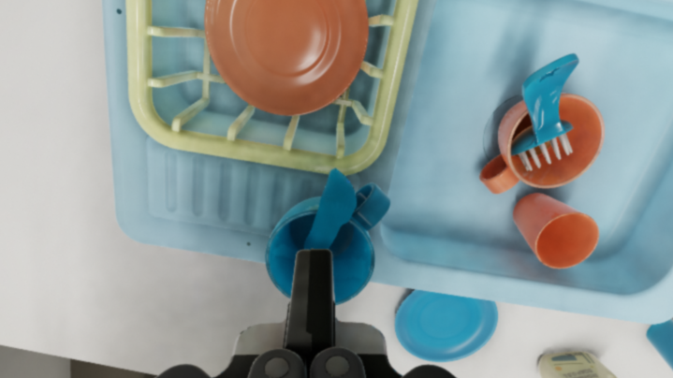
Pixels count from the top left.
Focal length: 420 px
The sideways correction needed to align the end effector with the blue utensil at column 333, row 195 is 0.6cm to the right.
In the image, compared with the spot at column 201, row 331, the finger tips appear higher.
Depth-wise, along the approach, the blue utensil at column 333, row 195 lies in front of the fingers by 6.0cm.
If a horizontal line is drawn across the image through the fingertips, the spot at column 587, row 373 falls below it.
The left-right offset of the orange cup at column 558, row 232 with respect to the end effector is 17.2cm to the right.
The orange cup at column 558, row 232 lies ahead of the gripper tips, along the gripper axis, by 15.0cm.
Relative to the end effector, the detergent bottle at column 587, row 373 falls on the right.
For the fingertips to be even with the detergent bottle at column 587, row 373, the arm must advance 13.8cm.
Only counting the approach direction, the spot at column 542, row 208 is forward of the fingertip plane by 14.1cm.
